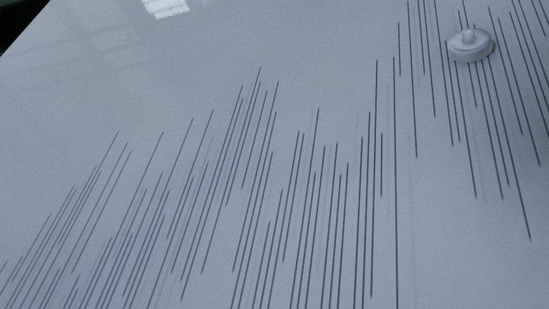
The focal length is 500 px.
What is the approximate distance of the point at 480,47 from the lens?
349 mm

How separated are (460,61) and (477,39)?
0.019 m

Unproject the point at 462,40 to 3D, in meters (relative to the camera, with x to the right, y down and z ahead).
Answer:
(0.135, -0.082, 0.360)

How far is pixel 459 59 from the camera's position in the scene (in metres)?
0.358

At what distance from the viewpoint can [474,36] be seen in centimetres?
35.4

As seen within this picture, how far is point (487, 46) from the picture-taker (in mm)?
350

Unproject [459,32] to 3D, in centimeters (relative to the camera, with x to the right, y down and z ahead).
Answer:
(13.6, -9.0, 36.9)

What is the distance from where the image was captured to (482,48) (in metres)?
0.349

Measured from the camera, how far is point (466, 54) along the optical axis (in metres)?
0.352

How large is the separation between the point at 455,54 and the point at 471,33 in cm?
1.7

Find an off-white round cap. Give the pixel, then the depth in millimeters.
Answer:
[461,47], 357 millimeters

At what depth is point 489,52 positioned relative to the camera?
1.163ft

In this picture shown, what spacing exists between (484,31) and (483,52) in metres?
0.019

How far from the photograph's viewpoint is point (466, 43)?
1.171ft
